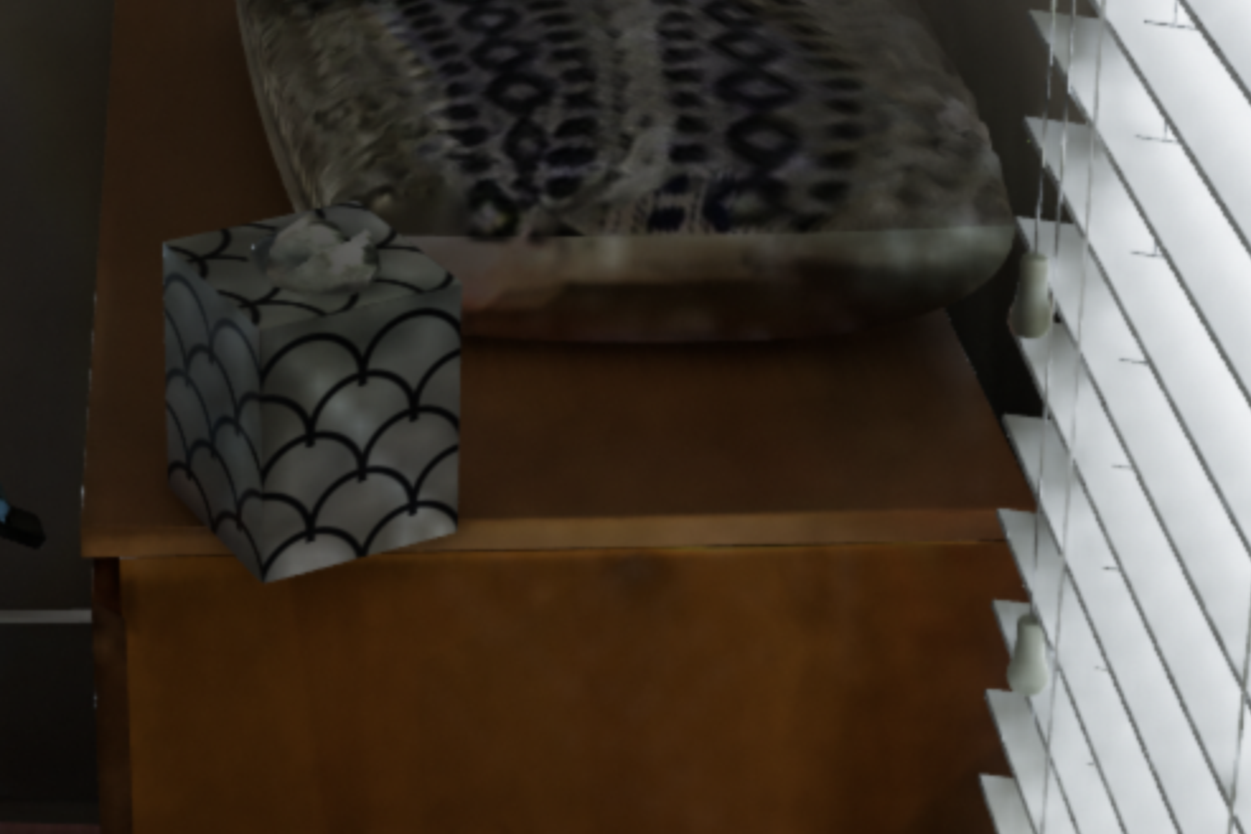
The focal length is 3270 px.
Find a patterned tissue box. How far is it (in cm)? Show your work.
Location: (375, 469)
Edges: (165, 394), (459, 388)
Size in the image = √((459 - 165)² + (394 - 388)²) = 294 px
Actual size ≈ 15.1 cm
Distance from the camera = focal length × actual size / size in the image = 3270 × 15.1 / 294 = 167.9 cm
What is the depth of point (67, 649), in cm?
272.8
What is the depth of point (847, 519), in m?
1.625
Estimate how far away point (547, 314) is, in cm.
177.3
